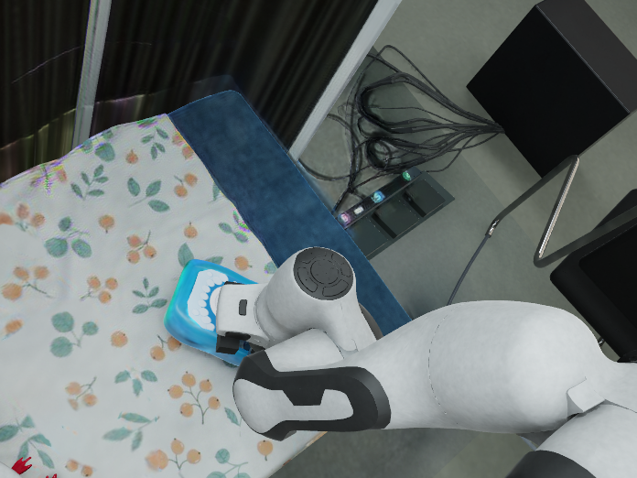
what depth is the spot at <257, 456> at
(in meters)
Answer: about 1.096 m
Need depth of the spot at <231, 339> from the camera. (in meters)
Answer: about 0.938 m
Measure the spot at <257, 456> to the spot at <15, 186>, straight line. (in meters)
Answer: about 0.555 m
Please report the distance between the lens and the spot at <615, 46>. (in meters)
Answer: about 2.275 m
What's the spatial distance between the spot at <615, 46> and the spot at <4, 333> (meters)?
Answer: about 1.961 m
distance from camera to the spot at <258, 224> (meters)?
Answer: about 1.264 m
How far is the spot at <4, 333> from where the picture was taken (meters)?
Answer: about 1.052 m
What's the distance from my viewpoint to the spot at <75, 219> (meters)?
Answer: about 1.154 m
